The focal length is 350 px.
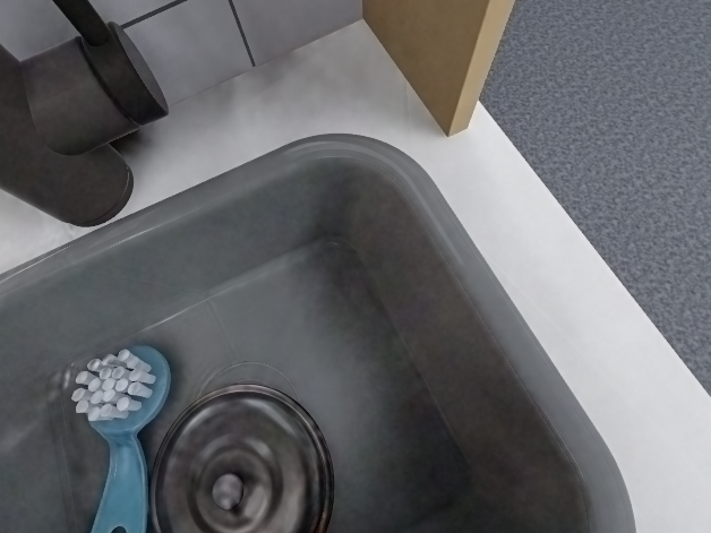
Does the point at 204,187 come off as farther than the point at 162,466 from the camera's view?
No

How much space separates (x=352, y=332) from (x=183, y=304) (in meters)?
0.095

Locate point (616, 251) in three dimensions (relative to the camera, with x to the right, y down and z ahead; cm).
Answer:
(53.7, -3.0, 79.8)

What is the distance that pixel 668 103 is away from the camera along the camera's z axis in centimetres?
91.2

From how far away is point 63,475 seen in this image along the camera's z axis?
16.1 centimetres

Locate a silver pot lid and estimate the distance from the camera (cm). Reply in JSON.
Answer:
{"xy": [257, 479], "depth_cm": 15.4}

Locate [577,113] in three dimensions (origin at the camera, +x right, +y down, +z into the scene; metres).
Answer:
(0.521, -0.366, 0.913)

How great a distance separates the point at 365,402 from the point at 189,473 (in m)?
0.089

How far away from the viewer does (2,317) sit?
13.2 centimetres

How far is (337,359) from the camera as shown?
7.09 inches

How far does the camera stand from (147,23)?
4.94 inches

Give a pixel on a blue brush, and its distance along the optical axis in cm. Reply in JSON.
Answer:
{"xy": [106, 398], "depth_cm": 15.0}

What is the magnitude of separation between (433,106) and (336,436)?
152 millimetres

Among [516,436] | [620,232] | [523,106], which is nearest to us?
[516,436]

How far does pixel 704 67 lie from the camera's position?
0.941 meters

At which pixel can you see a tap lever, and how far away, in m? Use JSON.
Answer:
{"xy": [117, 69], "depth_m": 0.100}

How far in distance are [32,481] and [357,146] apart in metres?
0.212

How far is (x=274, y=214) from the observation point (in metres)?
0.157

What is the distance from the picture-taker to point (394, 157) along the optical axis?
0.446 feet

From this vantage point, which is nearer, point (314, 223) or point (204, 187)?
point (204, 187)
